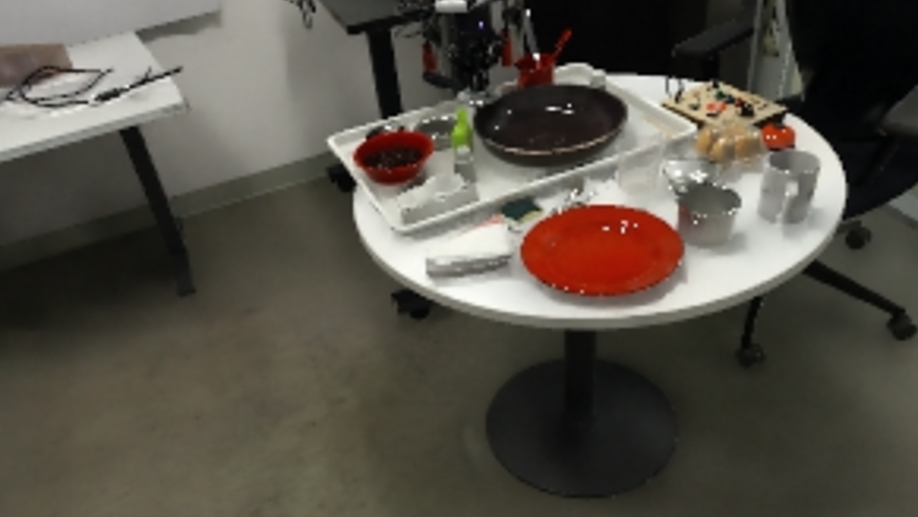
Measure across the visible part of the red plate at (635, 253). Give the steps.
Real size ≈ 25.7 cm
Opposite edges: (520, 250), (683, 250)
Size in pixels = 683 - 520 = 163 px
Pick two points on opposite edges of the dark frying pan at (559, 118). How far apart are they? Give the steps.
Real size ≈ 30.7 cm
Opposite edges: (476, 135), (627, 116)
Size in pixels = √((627 - 476)² + (135 - 116)²) = 152 px
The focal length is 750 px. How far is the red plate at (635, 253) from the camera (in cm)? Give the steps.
Distance = focal length · real size / size in pixels = 750 · 25.7 / 163 = 118.3 cm
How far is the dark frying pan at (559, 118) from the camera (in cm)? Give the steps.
Distance = focal length · real size / size in pixels = 750 · 30.7 / 152 = 151.5 cm
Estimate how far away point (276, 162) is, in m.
3.05
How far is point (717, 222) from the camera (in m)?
1.18
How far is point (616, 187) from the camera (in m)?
1.40
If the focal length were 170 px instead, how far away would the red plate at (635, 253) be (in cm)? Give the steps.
Distance = focal length · real size / size in pixels = 170 · 25.7 / 163 = 26.8 cm
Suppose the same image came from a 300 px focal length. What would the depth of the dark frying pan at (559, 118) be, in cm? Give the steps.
Distance = focal length · real size / size in pixels = 300 · 30.7 / 152 = 60.6 cm
